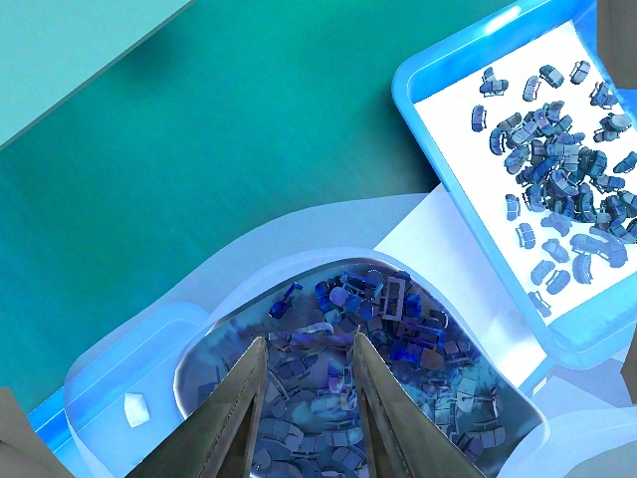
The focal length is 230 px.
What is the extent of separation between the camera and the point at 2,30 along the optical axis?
0.808ft

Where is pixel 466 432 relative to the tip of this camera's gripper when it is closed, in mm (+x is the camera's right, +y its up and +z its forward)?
(100, -80, 49)

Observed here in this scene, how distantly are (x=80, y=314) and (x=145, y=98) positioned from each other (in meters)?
0.242

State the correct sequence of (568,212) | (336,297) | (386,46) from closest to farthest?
(336,297)
(568,212)
(386,46)

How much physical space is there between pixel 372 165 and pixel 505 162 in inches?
5.49

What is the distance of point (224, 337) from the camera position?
150 millimetres

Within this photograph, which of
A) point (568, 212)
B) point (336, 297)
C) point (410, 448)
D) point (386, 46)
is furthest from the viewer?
point (386, 46)

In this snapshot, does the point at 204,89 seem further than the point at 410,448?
Yes

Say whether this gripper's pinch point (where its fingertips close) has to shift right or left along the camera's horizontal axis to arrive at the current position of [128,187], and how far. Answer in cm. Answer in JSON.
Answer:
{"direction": "left", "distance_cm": 20.1}

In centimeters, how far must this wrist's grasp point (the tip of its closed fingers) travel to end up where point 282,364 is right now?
6.1

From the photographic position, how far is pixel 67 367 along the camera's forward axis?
233 mm

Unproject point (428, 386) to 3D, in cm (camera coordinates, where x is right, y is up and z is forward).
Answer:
(7.0, -9.4, 14.4)

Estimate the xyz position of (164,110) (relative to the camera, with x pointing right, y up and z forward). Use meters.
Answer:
(-0.170, 0.142, 0.249)

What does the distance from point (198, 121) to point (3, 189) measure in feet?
0.717

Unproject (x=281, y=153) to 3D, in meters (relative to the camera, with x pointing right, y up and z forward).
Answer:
(-0.041, 0.094, 0.249)

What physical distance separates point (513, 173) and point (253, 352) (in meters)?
0.302

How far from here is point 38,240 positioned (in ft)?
0.785

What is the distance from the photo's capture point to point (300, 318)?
15.1 centimetres

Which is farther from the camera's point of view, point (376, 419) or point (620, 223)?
point (620, 223)

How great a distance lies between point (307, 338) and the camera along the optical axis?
88 mm

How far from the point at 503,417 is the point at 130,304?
33.6cm

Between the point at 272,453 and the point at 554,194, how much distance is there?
0.342m

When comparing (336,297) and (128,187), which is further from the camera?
(128,187)

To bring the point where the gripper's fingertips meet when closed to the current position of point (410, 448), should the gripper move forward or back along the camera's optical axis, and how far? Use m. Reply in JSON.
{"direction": "back", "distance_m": 0.050}

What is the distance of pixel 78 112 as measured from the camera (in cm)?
24.7

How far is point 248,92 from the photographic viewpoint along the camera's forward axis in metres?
0.252

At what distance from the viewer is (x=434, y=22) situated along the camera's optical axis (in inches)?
10.23
